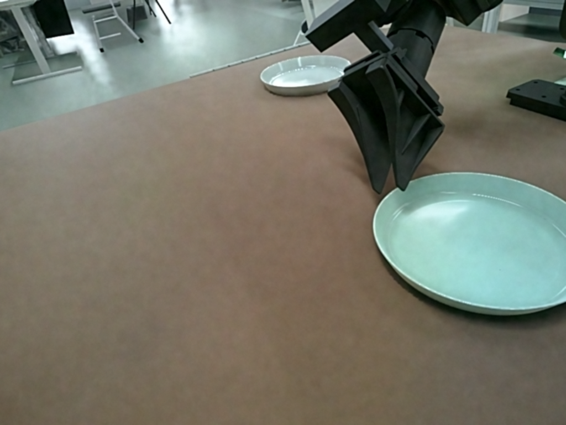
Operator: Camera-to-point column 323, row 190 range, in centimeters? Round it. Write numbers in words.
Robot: forty-six centimetres
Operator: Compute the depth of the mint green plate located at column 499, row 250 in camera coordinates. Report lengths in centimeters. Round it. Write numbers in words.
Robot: thirty-five centimetres
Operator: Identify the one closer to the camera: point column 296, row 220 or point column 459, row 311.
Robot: point column 459, row 311
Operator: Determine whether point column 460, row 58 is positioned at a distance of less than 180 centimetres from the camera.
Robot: yes
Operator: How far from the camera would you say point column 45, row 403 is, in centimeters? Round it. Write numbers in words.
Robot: twenty-nine centimetres
